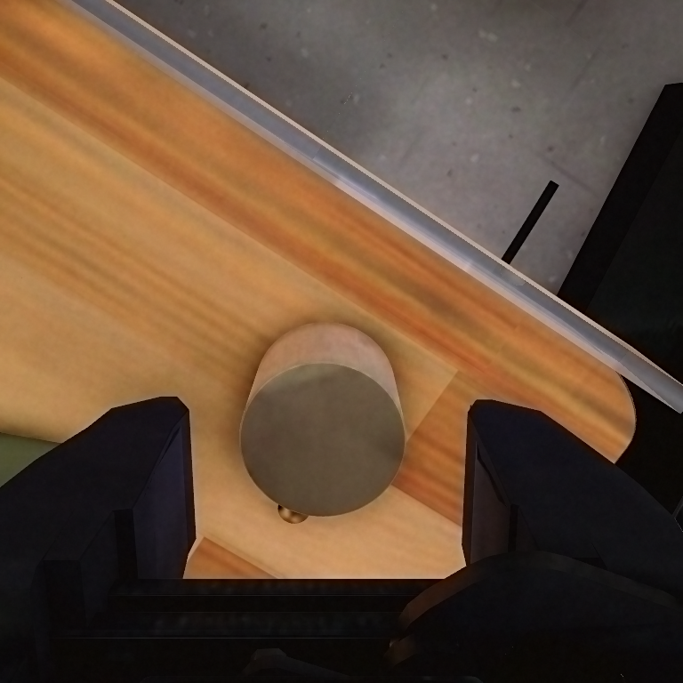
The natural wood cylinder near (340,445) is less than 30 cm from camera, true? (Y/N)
Y
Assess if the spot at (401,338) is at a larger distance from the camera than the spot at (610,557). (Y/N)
Y
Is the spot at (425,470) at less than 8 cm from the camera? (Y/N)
N
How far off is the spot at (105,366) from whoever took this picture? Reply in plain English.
Estimated at 16.7 cm.
